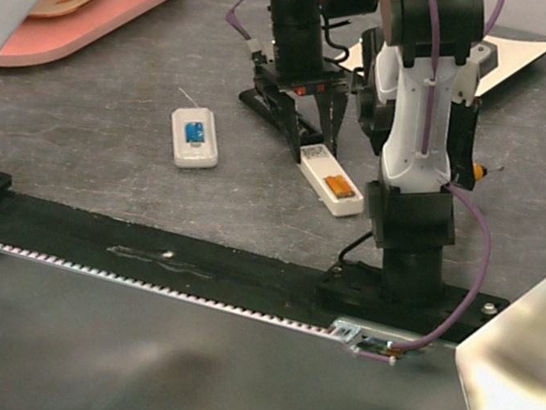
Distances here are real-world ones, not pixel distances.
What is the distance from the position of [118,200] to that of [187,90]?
30.4cm

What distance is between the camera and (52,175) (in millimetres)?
3303

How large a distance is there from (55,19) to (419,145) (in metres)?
0.88

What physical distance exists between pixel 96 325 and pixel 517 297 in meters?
0.44

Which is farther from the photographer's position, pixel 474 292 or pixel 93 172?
pixel 93 172

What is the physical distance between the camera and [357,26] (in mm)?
3692

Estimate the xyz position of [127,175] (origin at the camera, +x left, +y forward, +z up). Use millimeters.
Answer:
(165, 3304, 33)

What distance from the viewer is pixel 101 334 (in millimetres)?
2967

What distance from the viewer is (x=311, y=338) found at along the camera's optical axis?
9.712 ft

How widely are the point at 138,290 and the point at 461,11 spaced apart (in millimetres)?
522

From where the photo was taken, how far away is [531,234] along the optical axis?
3.18 meters

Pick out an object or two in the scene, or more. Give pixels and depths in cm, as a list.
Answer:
- white remote control (315,157): 330.5 cm

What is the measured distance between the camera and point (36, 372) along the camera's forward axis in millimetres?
2897

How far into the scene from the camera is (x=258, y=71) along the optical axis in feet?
11.00

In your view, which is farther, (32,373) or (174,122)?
(174,122)

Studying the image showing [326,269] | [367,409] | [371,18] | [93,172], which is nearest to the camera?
[367,409]

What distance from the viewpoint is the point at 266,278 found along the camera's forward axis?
308.1 centimetres

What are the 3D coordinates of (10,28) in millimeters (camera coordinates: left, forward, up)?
(288, 3186, 193)
